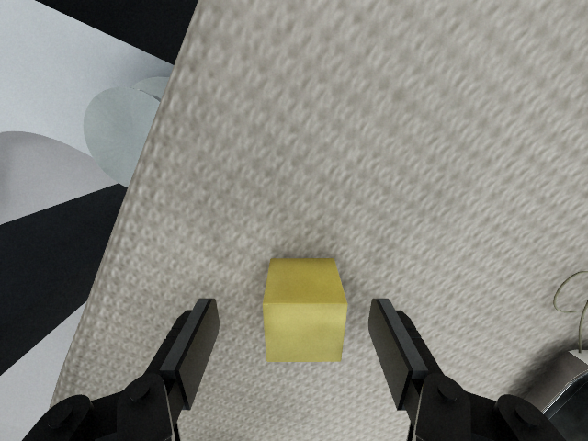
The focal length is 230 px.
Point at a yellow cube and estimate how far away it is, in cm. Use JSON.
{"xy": [300, 332], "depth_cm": 10.3}
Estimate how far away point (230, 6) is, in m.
0.086
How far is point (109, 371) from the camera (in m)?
0.168
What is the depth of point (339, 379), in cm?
17.2
